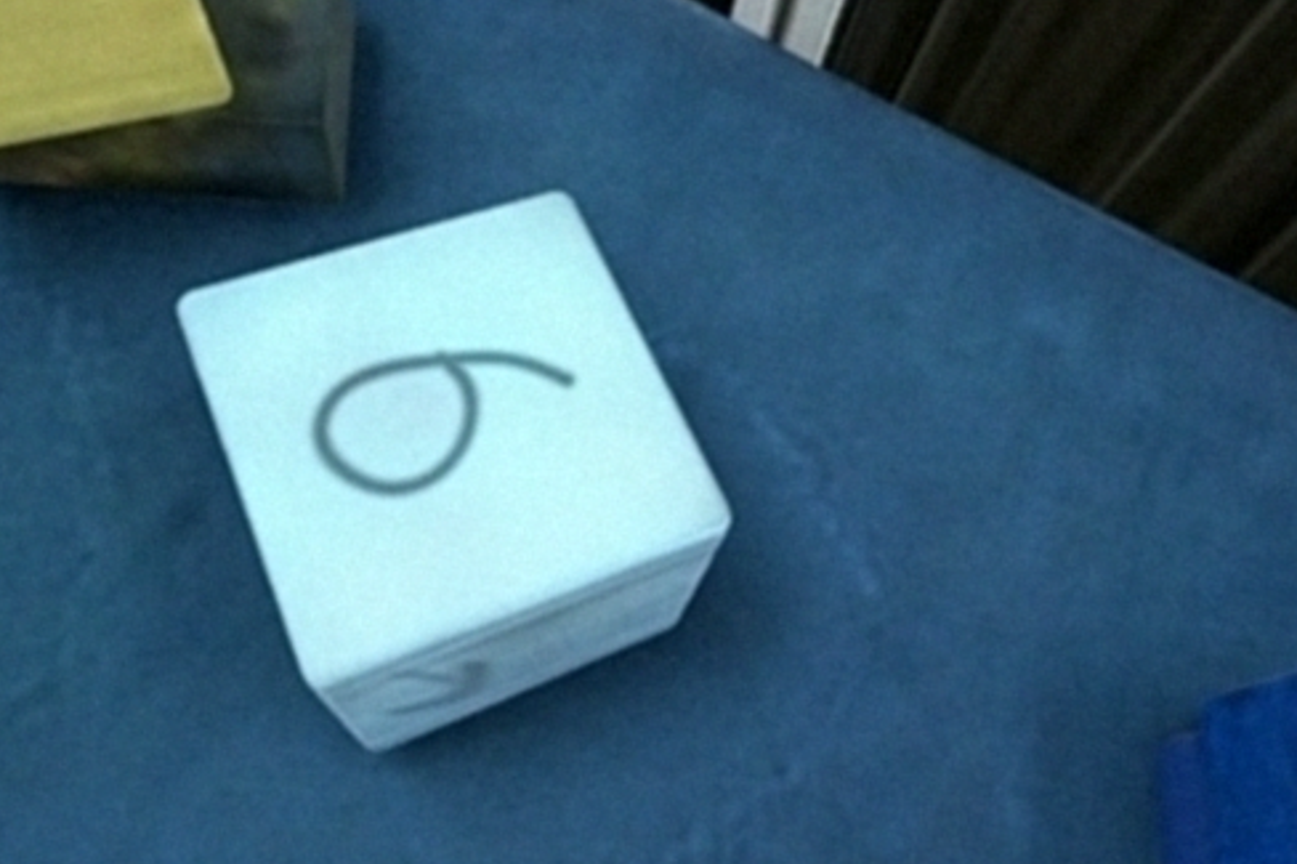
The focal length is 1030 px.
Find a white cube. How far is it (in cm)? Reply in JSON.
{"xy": [437, 445], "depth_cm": 16.3}
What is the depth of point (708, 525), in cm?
16.5
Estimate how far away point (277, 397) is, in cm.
16.3
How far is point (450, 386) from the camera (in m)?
0.17
